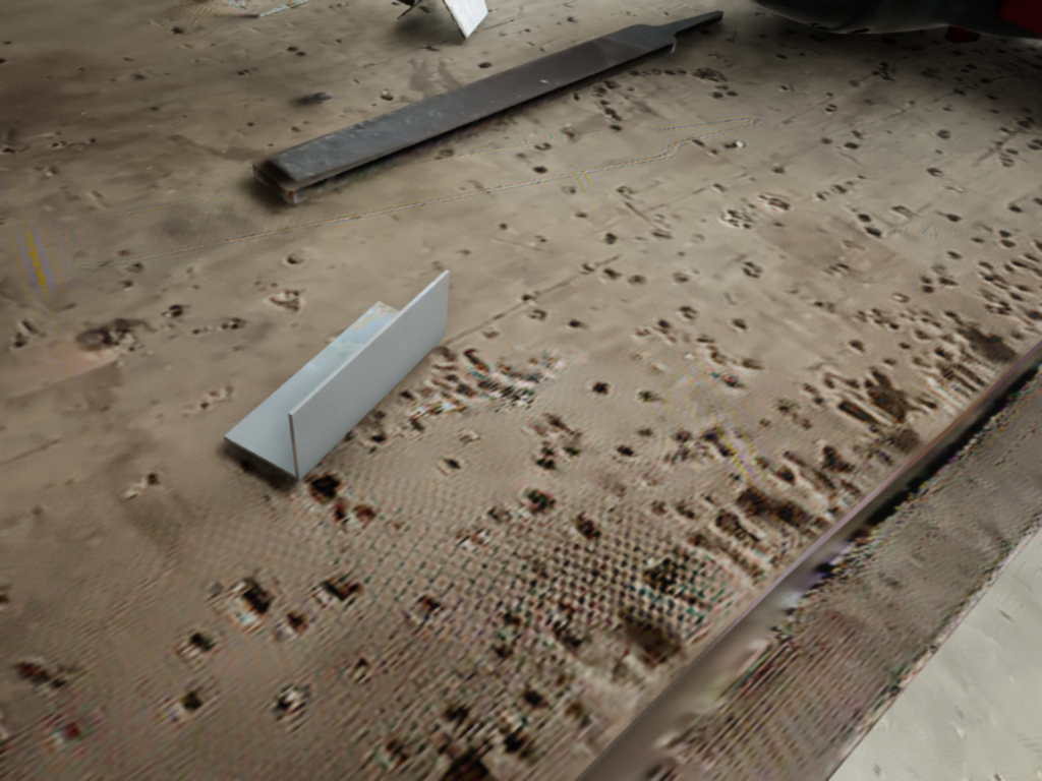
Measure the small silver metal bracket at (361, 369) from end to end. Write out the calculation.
Physical size ≈ 4.9 cm
Endpoints: (260, 459), (447, 295)
Apparent size = √((447 − 260)² + (459 − 295)²) = 249 px
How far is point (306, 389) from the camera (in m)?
0.169
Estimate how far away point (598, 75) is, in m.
0.275
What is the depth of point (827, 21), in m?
0.311
